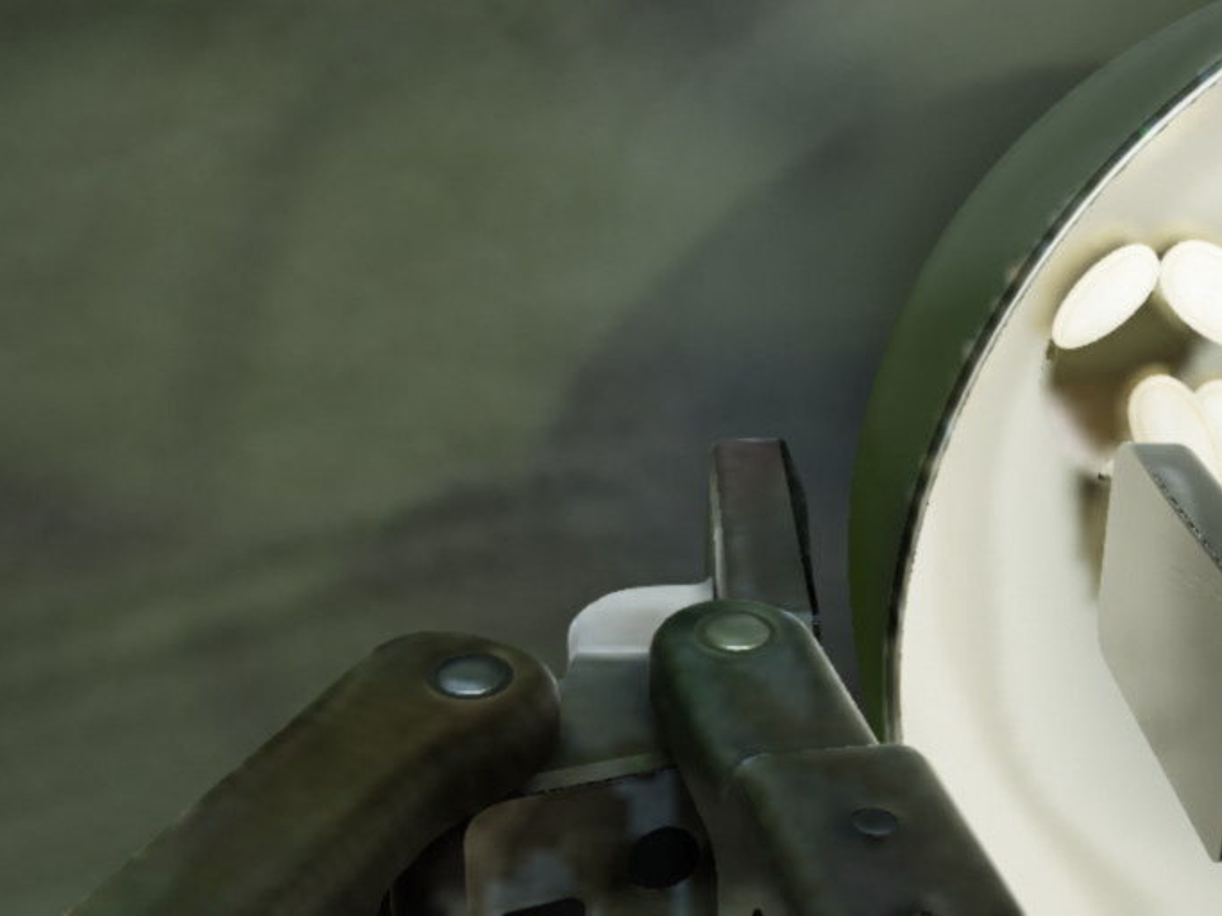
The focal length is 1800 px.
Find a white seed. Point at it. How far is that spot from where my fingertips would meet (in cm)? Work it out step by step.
Where the fingertips would meet: at (936, 531), depth ~ 17.3 cm
White seed: at (1099, 296), depth ~ 21.9 cm
Ahead = object depth - fingertip depth = 21.9 - 17.3 = 4.6 cm
Right of the fingertips ~ 2.8 cm
Down from the fingertips ~ -2.4 cm
Distance = sqrt(ahead**2 + right**2 + down**2) = sqrt(4.6**2 + 2.8**2 + (-2.4)**2) = 5.9 cm
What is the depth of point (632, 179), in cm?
20.4
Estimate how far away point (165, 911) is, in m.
0.095
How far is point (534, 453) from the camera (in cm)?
21.1
